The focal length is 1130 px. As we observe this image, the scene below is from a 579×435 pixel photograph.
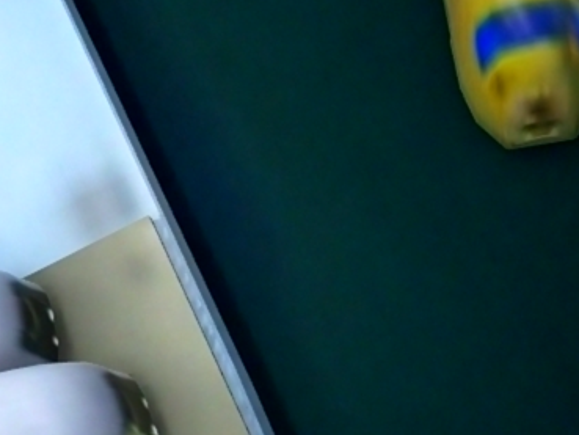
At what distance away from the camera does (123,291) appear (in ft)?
0.83

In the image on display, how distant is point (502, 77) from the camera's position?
9.72 inches

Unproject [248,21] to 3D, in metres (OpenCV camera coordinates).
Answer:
(-0.011, -0.051, 0.293)

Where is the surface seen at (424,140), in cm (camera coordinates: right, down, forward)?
(3.1, -1.8, 27.3)

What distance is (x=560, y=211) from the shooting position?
262 millimetres

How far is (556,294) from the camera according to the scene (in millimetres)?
256

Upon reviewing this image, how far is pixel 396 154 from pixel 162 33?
71mm

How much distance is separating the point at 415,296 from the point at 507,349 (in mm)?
23

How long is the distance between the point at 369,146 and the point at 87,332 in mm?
81

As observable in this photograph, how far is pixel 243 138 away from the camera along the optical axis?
0.28 meters

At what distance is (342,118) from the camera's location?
279mm

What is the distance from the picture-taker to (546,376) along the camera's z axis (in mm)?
251

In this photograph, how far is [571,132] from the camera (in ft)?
0.86

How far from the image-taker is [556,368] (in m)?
0.25

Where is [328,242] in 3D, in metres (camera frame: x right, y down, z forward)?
(0.009, 0.006, 0.269)
